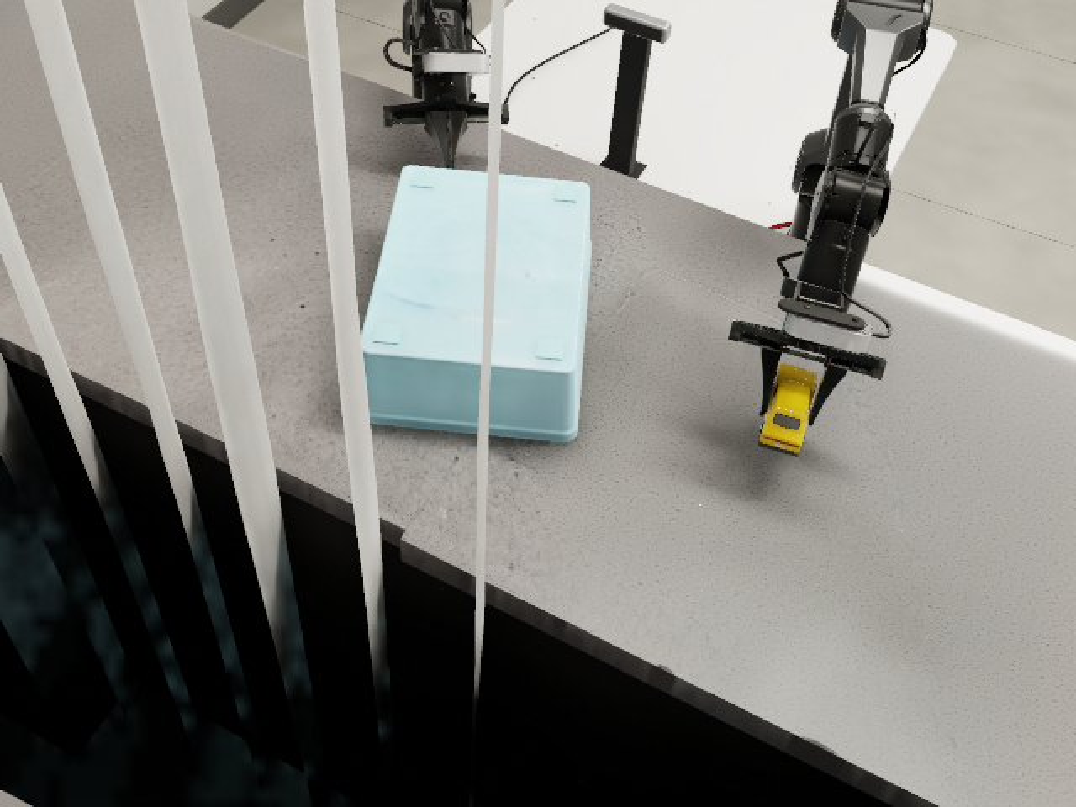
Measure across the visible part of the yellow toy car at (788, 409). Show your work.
Physical size ≈ 4.1 cm
Endpoints: (768, 403), (808, 415)
Apparent size = √((808 − 768)² + (415 − 403)²) = 42 px
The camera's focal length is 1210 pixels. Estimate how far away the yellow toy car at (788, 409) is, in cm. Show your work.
Distance from the camera = focal length × physical size ÷ apparent size = 1210 × 4.1 ÷ 42 = 118.1 cm
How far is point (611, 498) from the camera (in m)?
1.218
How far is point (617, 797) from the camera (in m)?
1.382
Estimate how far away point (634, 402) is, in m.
1.304
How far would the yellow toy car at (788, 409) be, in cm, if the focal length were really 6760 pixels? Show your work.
Distance from the camera = focal length × physical size ÷ apparent size = 6760 × 4.1 ÷ 42 = 659.9 cm
